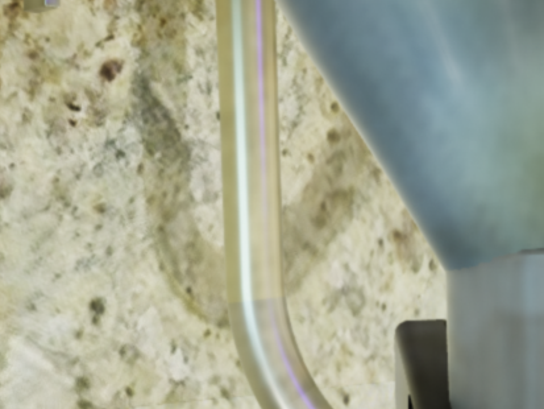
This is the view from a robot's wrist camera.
The distance separating the tap spout seen at column 245, row 301 and the surface at column 196, row 106 is roughly 104mm.
Comparing the tap spout seen at column 245, row 301 with the surface at column 196, row 106, the object at greater depth is the surface at column 196, row 106.
The surface at column 187, row 337 and the surface at column 393, row 261 differ in depth, and the closer of them is the surface at column 187, row 337.
Comparing how far the surface at column 459, row 25 and the surface at column 196, row 231 are from the camera, the farther is the surface at column 196, row 231.
Measured from the camera, the surface at column 391, row 306 is 555mm away.
